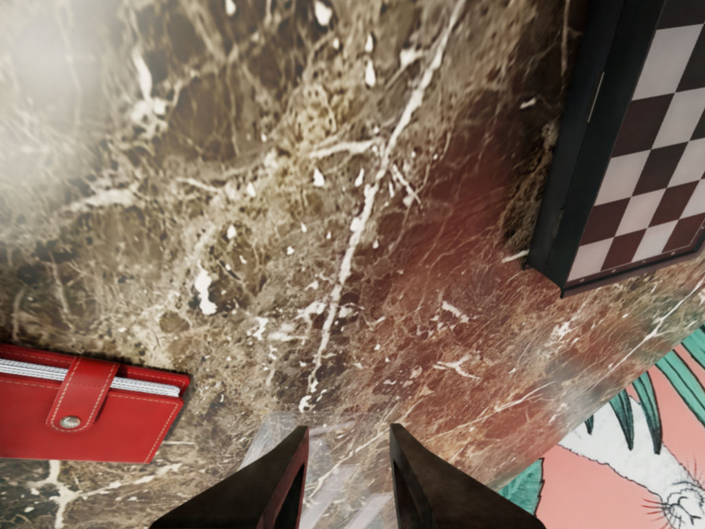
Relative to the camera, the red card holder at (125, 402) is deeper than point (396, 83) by 3.5 cm.
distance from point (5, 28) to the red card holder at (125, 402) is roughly 18.3 cm
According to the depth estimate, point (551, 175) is 20.3 cm from the camera.
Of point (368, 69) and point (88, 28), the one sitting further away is point (368, 69).
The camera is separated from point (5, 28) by 10.9 cm.
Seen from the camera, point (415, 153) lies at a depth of 17.5 cm.
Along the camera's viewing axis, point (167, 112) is 13.4 cm out.
